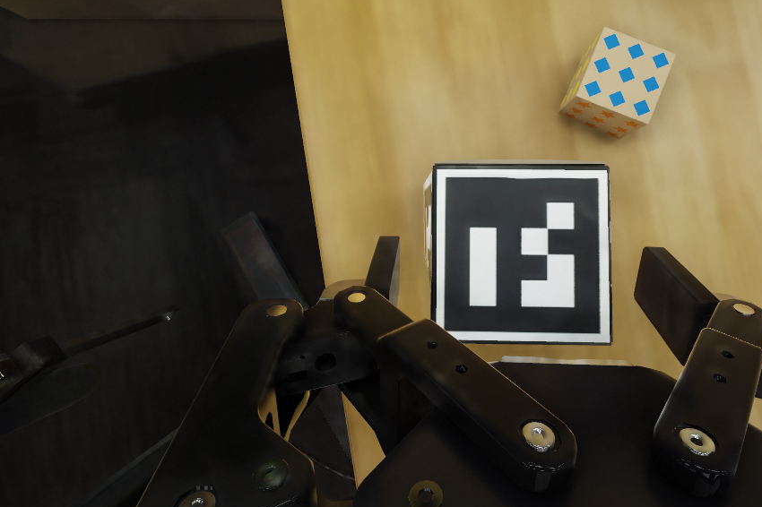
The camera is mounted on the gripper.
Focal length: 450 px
<question>Advance the TCP 2 in along its approach direction: would it remain short of pixel <730, 14>? True or false?</question>
<answer>true</answer>
<question>How big is the sideways gap from the hand to pixel <730, 14>, and which way in inches? No need to be exact.</question>
<answer>right 4 in</answer>
<question>In the image seen by the wrist camera, must the arm shift upward or downward to aim at pixel <730, 14>?</question>
<answer>up</answer>
